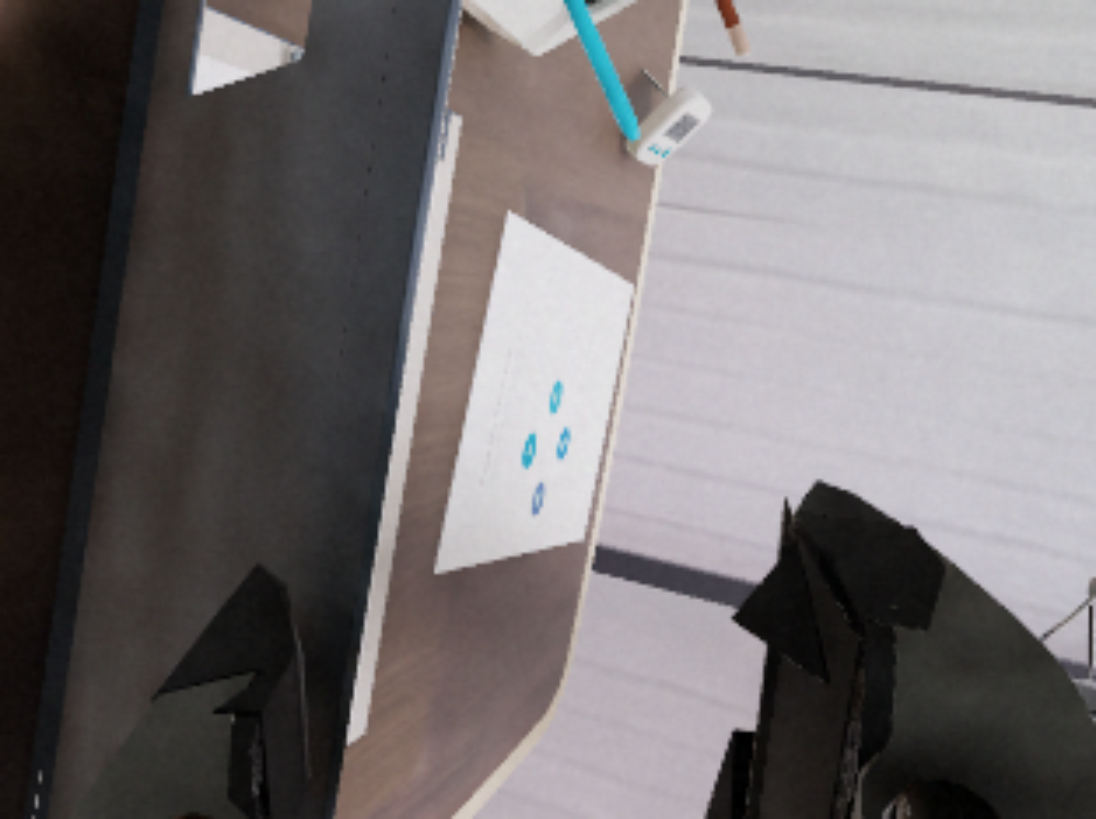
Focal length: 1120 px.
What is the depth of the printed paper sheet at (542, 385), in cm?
74.8
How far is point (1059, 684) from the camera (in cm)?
9.5
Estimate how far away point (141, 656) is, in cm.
24.7
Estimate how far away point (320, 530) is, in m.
0.148
